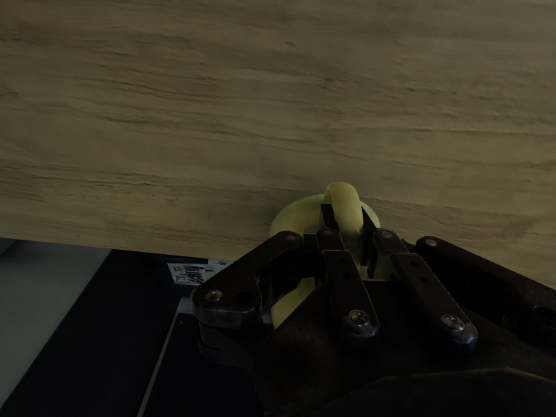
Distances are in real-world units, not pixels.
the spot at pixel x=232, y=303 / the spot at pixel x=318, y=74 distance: 6.5 inches.
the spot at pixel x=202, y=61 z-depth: 7.1 inches.
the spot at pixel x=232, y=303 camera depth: 3.2 inches.
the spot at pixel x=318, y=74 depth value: 7.1 inches.
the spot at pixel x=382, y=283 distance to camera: 3.8 inches.
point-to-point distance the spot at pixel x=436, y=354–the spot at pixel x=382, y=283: 1.2 inches.
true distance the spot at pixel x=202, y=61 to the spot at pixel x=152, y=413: 28.8 inches.
